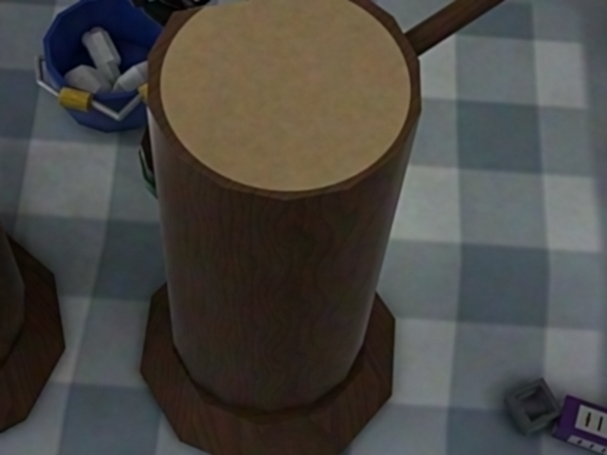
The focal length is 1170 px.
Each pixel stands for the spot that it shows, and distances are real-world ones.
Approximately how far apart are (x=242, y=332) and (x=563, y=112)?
12.91 inches

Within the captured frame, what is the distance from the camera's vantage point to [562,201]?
29.31 inches

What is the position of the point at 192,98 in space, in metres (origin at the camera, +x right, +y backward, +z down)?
(-0.043, -0.452, -0.050)

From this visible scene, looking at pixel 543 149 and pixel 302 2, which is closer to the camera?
pixel 302 2

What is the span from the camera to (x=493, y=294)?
0.711 metres

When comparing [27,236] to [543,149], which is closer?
[27,236]

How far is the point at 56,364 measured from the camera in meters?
0.673

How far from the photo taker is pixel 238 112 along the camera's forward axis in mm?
450

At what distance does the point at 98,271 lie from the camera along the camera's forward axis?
0.704 metres

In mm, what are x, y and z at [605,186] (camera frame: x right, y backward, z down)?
(194, -751, -26)

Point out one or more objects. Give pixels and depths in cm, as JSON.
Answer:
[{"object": "brown column", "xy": [271, 315], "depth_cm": 52.7}]

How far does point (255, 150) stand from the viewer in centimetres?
44.3

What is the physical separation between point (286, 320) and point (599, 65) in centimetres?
37.0

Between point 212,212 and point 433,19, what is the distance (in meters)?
0.131

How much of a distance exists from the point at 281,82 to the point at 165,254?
0.135 metres

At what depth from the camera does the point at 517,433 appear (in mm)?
670

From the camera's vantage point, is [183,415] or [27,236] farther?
[27,236]

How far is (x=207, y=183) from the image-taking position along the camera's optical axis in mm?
441
